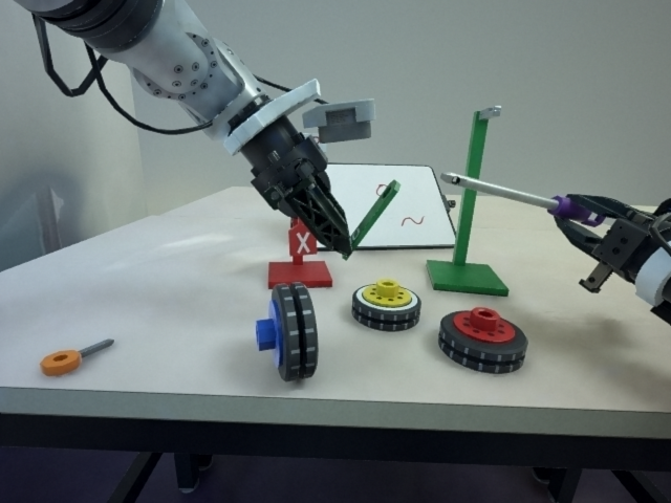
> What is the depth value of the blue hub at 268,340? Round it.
24 cm
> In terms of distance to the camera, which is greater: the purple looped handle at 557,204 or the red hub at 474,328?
the purple looped handle
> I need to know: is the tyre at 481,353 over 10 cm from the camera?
yes
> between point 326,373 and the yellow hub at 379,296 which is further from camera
the yellow hub at 379,296
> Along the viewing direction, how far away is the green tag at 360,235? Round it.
30 cm
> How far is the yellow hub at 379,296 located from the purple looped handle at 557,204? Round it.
21 cm
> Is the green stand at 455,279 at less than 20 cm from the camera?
no
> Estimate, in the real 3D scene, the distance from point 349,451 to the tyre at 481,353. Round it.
13 cm
